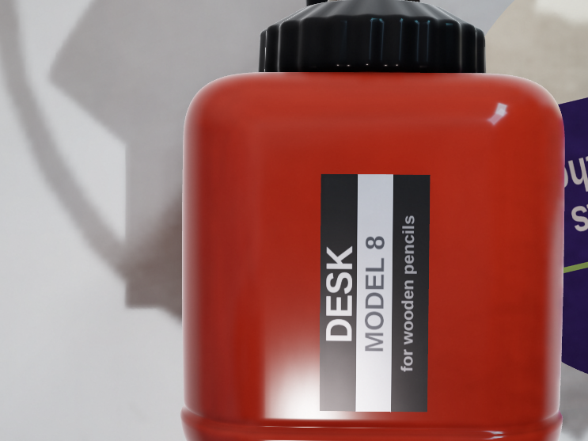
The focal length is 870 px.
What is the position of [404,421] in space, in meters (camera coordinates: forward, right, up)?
(0.128, 0.016, -0.030)

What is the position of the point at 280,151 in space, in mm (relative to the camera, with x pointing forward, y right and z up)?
(128, -2, 10)

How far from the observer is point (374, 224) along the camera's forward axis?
12.7 centimetres

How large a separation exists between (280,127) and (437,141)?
0.076 feet

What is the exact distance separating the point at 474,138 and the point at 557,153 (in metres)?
0.01

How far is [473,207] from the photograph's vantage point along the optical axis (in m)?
0.13

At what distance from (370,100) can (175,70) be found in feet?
0.42

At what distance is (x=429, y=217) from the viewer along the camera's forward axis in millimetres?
126

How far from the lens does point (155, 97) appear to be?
0.24 meters

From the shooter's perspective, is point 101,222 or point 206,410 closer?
point 206,410

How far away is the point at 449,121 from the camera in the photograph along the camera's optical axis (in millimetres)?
126

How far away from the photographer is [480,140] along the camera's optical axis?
0.413 ft

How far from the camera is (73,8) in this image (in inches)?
9.64

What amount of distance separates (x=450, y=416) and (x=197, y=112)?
60mm

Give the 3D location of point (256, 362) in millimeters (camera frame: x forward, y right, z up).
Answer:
(130, -6, -21)

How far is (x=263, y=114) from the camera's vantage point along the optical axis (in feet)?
0.42

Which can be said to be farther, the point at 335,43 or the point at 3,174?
the point at 3,174

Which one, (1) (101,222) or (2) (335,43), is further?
(1) (101,222)

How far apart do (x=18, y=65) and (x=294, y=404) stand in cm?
15.7

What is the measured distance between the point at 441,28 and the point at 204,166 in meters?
0.04

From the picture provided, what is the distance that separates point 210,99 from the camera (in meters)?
0.13
